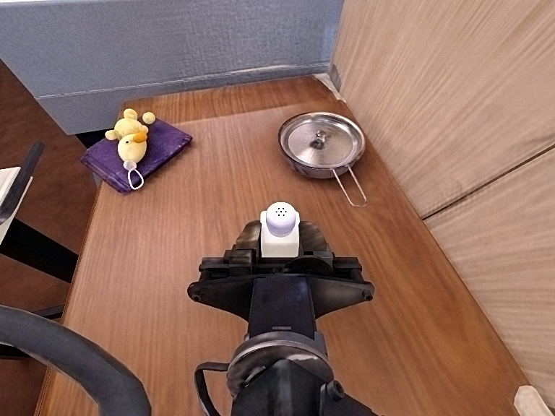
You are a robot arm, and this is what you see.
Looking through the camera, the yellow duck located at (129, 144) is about 27.8 centimetres away.
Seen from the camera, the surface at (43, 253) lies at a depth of 38.1 centimetres.
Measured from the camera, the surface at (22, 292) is 89.6 centimetres away.
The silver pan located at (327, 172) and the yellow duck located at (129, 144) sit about 22.8 centimetres from each other.
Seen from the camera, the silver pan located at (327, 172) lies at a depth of 27.6 centimetres.
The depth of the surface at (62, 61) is 34.3 centimetres.
